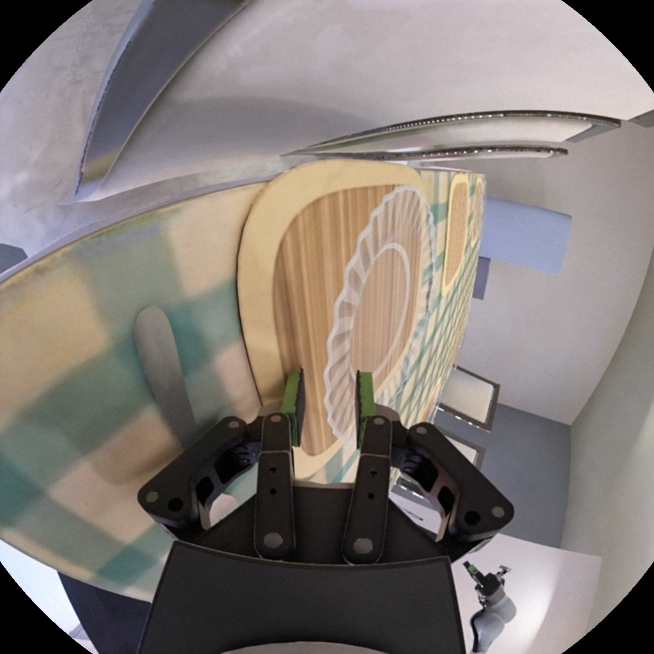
Please give the horizontal and the vertical move that line up the jaws with the surface at <409, 91>. (Unit: meters)
=> Right 0.055 meters and up 0.193 meters
Please give the horizontal and the vertical move that line up the jaws with the surface at <285, 138>. (Unit: meters)
=> Left 0.056 meters and up 0.175 meters
Please give the horizontal and the vertical move that line up the jaws with the surface at <106, 193>. (Unit: meters)
=> Left 0.258 meters and up 0.142 meters
